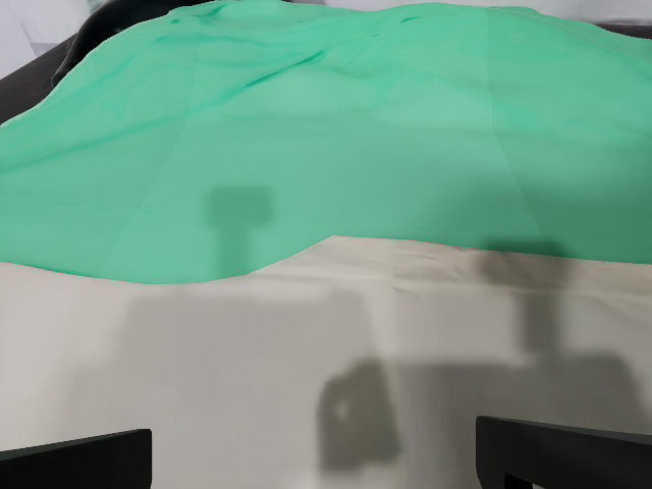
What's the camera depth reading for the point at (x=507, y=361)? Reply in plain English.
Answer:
It's roughly 198 mm from the lens.
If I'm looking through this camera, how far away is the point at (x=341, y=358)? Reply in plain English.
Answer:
Somewhere near 198 mm.
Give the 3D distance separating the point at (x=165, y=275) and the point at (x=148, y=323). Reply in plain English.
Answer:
Looks like 37 mm.
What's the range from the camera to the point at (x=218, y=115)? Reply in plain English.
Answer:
The point at (x=218, y=115) sits about 373 mm away.
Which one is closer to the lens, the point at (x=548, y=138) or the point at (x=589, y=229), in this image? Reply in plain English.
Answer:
I'd say the point at (x=589, y=229).
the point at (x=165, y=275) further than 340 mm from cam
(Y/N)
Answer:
N.
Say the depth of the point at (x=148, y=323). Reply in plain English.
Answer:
The camera is 214 mm from the point at (x=148, y=323).
